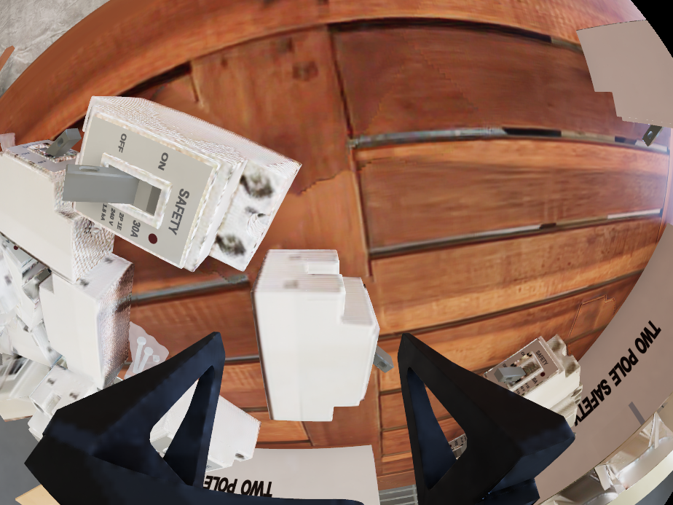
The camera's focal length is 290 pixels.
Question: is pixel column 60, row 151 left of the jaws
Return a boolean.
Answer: True

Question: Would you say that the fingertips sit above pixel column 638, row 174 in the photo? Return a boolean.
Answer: False

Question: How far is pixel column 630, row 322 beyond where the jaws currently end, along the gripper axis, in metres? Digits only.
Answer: 0.010

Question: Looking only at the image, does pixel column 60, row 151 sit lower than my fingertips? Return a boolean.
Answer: False

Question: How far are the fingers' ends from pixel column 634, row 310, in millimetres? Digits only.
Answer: 265

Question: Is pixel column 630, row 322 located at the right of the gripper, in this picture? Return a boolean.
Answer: True

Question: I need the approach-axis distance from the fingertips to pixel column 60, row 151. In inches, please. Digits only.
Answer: 0.4

